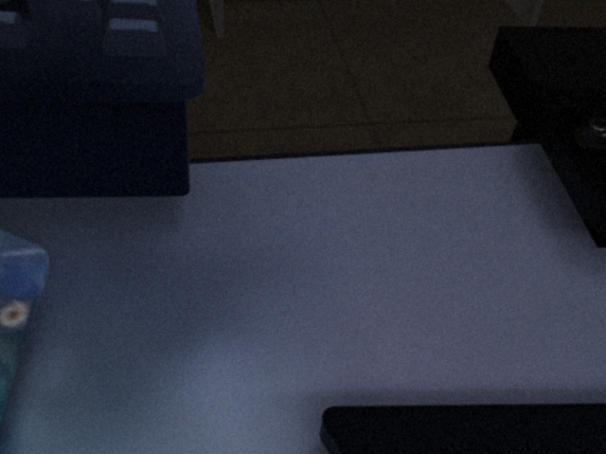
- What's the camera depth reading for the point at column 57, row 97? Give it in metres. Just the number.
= 0.196
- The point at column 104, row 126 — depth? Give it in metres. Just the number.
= 0.211
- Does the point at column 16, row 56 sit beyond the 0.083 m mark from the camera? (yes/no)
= Yes
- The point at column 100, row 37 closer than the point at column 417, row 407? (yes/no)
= No
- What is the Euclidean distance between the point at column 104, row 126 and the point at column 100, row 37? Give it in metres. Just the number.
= 0.026
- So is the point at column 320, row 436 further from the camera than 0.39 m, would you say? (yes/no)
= No
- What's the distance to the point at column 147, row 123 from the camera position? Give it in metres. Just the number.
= 0.212
